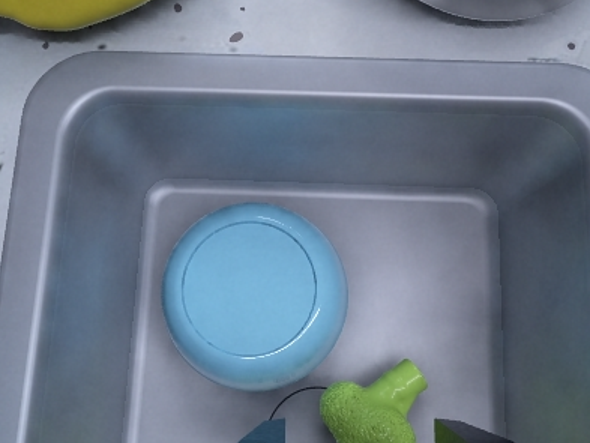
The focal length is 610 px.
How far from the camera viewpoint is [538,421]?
20.8 centimetres

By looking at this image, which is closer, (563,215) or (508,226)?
(563,215)

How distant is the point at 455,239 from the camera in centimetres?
25.1

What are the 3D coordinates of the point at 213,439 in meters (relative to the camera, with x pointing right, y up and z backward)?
(-0.032, -0.085, -0.236)

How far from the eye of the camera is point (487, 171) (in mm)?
237

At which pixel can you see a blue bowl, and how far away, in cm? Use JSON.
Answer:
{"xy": [258, 260], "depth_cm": 22.3}

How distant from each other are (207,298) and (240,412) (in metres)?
0.051

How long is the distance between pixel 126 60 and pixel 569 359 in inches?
6.67

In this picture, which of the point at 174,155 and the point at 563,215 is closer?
the point at 563,215

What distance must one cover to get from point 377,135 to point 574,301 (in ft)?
0.272

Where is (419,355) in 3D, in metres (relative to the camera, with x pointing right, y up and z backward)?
(0.049, -0.053, -0.242)

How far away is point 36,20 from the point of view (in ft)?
0.599

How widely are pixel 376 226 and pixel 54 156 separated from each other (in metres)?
0.128

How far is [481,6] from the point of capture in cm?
18.6

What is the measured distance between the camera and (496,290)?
0.245 m

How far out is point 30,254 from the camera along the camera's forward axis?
182mm

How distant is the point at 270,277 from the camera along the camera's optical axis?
22.2 cm

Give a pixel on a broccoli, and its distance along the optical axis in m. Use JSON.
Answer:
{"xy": [349, 412], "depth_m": 0.217}

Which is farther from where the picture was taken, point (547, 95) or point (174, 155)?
point (174, 155)
